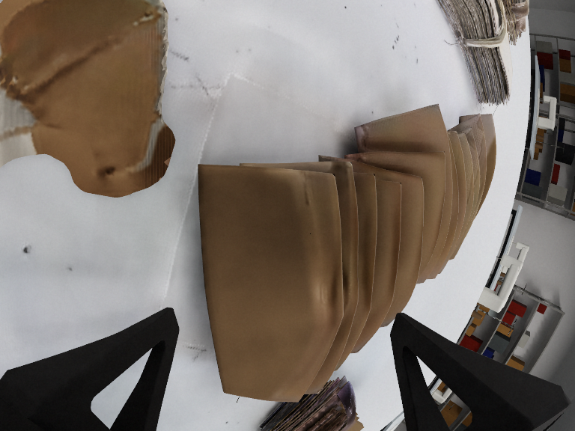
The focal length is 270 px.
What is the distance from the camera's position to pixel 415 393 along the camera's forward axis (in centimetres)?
7.6

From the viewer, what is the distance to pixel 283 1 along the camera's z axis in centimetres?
10.6

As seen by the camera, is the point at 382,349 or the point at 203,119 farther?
the point at 382,349

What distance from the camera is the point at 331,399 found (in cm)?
20.2

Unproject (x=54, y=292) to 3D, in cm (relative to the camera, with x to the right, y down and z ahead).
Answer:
(-10.9, 3.6, 8.6)

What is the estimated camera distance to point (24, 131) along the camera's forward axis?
0.200ft

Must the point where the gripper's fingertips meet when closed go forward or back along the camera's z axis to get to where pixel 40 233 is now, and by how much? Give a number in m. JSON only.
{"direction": "back", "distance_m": 0.026}

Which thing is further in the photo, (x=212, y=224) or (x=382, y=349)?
(x=382, y=349)

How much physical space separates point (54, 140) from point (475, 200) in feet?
1.05

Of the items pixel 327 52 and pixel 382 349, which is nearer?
pixel 327 52

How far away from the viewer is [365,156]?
145 mm

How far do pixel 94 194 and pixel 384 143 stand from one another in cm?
15.7

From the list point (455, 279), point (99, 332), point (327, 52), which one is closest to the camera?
point (99, 332)

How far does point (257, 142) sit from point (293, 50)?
0.05 metres

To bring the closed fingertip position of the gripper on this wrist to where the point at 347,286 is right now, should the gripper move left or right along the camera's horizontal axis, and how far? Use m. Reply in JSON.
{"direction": "right", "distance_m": 0.032}

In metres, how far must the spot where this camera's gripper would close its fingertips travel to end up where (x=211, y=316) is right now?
0.04

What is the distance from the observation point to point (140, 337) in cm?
7.4

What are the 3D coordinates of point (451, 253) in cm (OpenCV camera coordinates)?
(16.6, 3.8, 23.2)

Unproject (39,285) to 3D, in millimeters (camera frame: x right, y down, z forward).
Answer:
(-114, 32, 81)

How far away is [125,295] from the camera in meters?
0.11

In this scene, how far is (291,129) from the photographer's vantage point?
134 millimetres

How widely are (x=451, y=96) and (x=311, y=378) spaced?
29.0cm

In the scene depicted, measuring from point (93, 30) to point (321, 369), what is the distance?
206mm

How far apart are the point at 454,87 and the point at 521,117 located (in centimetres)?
63.0

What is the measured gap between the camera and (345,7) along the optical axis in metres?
0.13

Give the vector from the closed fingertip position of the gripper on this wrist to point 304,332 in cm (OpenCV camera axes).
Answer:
(1.0, 1.2, 2.1)

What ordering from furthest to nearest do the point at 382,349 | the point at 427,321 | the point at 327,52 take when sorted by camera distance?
1. the point at 427,321
2. the point at 382,349
3. the point at 327,52
